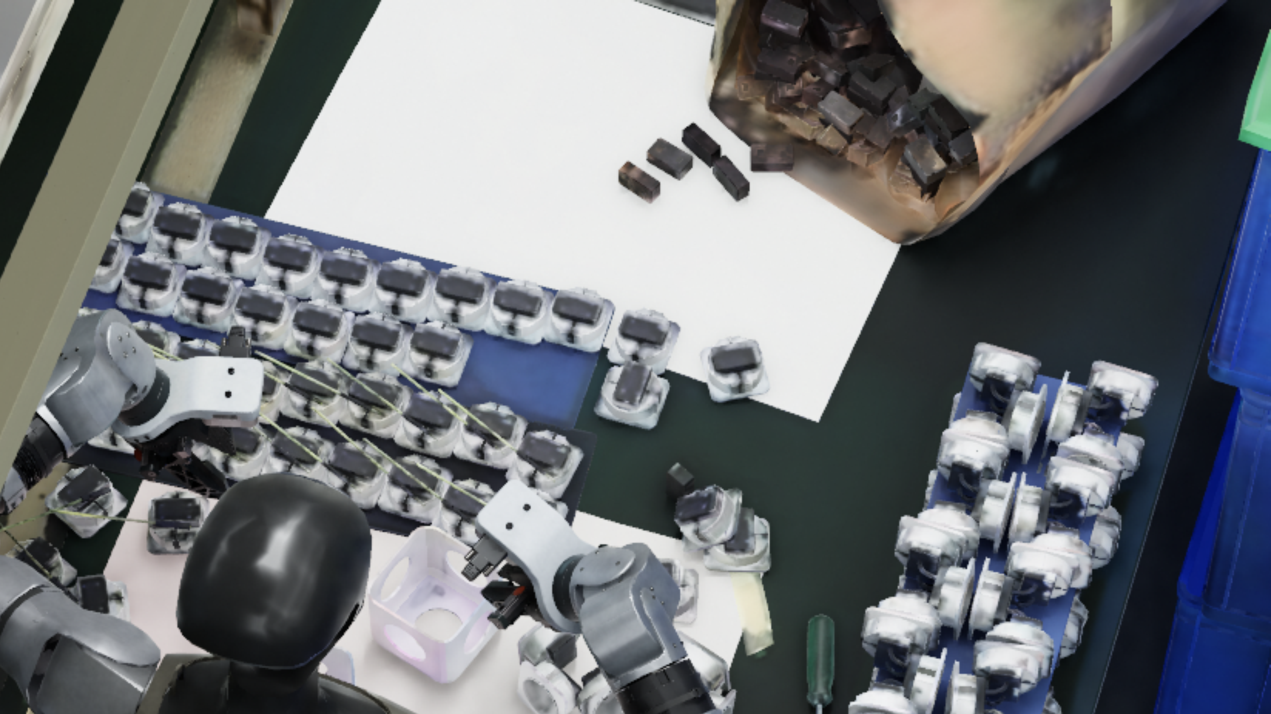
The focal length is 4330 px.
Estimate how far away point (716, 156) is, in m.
3.515
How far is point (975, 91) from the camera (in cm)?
333.9
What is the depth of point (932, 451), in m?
3.400
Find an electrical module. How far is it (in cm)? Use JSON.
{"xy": [512, 304], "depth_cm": 343.5}
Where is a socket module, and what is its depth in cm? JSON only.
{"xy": [1071, 484], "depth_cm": 327.1}
